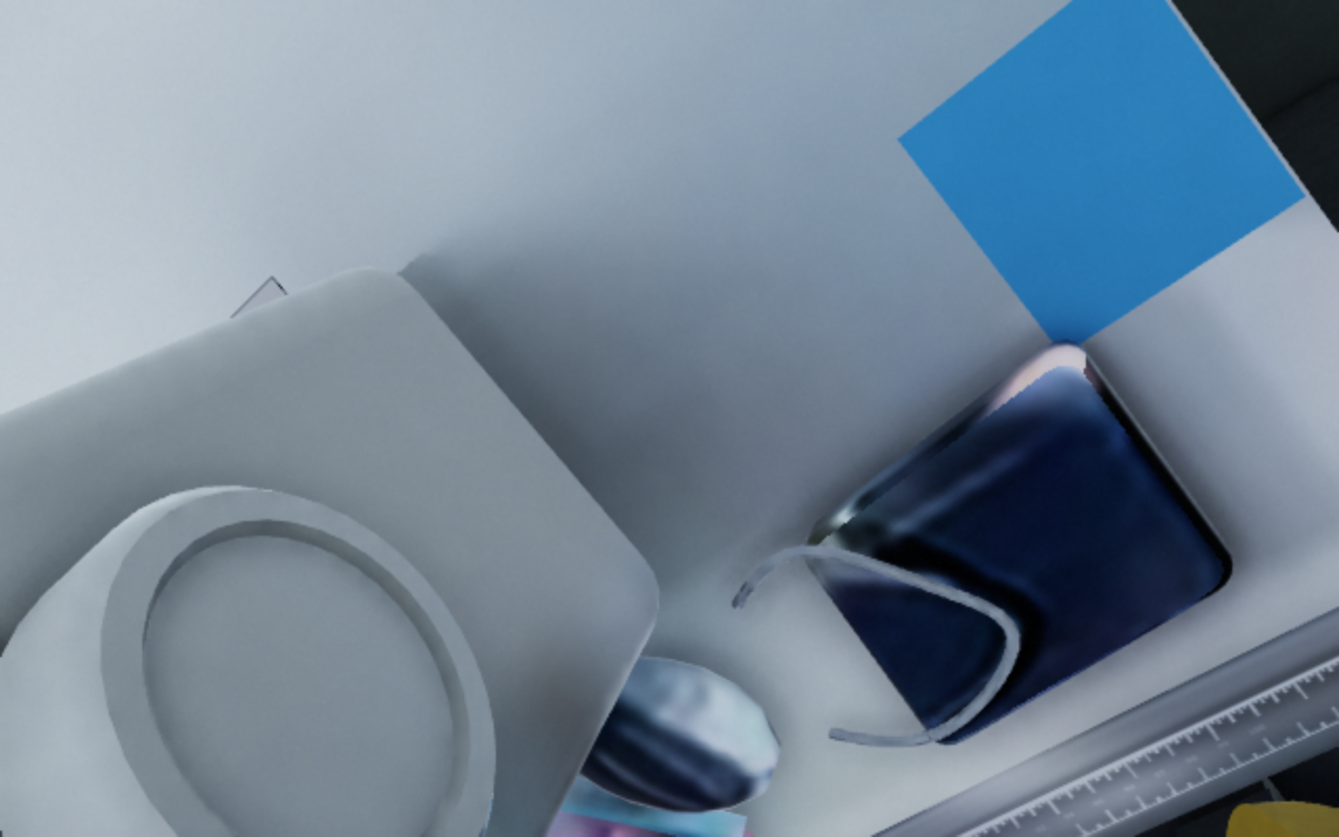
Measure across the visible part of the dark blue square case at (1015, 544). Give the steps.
Physical size: about 7.9 cm
Opposite edges: (939, 428), (1094, 663)
Apparent size = sqrt((1094 - 939)^2 + (663 - 428)^2) = 282 px
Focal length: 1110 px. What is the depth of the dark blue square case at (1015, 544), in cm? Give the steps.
Distance = focal length * physical size / apparent size = 1110 * 7.9 / 282 = 31.1 cm
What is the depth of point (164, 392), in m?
0.217
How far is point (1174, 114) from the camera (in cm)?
26.9
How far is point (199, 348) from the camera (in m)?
0.235
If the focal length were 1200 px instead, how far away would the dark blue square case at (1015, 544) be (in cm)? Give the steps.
Distance = focal length * physical size / apparent size = 1200 * 7.9 / 282 = 33.6 cm
